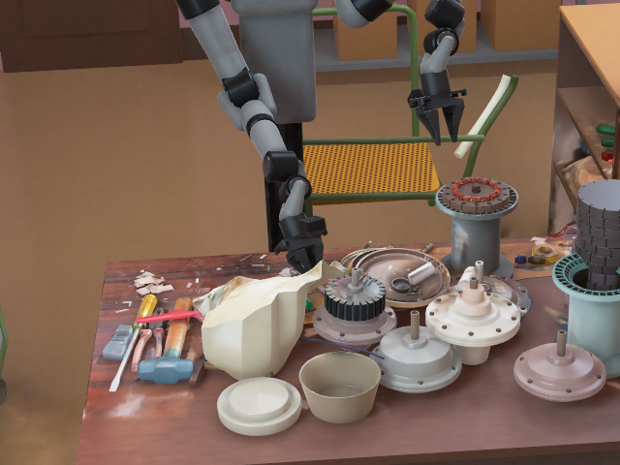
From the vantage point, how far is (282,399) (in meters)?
2.34

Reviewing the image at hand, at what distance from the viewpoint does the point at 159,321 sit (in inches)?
103.24

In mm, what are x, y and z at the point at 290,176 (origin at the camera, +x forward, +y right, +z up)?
(2752, -41, 114)

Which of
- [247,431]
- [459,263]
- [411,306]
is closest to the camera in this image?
[247,431]

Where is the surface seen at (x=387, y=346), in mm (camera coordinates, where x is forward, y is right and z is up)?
(2397, 138, -202)

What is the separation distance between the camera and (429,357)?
7.743ft

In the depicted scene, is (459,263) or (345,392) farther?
(459,263)

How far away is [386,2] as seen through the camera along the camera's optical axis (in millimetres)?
2970

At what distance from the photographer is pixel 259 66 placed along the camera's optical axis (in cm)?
312.0

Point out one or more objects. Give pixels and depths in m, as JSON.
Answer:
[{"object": "white fan motor", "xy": [499, 322], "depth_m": 2.419}, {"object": "white stepped disc", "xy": [272, 407], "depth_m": 2.320}, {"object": "brown motor stator", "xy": [498, 197], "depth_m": 2.640}, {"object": "pink motor", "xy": [568, 370], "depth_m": 2.319}, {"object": "translucent plastic bag", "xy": [262, 335], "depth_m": 2.412}, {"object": "beige bowl", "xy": [352, 399], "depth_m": 2.288}]

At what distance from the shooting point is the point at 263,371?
95.68 inches

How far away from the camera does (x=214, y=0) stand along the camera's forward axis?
2939mm

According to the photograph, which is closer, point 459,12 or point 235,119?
point 459,12

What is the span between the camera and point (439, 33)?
266.2 centimetres

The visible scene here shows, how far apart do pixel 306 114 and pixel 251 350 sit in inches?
36.41

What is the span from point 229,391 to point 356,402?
0.24 meters

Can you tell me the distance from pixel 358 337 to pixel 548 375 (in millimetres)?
355

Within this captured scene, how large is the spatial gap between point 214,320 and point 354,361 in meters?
0.26
